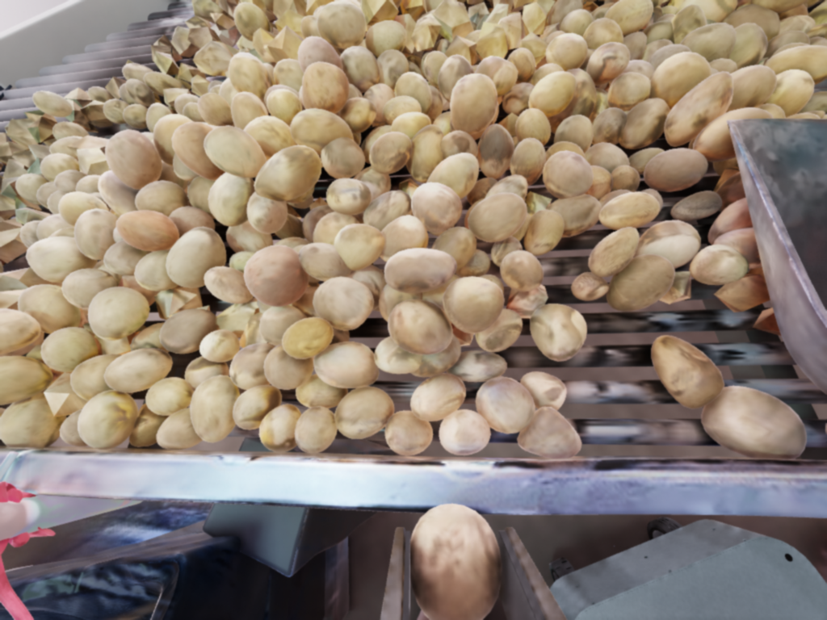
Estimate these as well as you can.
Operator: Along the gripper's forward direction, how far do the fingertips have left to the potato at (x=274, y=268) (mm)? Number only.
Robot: 76
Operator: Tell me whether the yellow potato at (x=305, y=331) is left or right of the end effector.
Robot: left
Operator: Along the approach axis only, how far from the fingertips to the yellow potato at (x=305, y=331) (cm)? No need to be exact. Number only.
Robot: 8
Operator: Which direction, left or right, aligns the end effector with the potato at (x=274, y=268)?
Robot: left
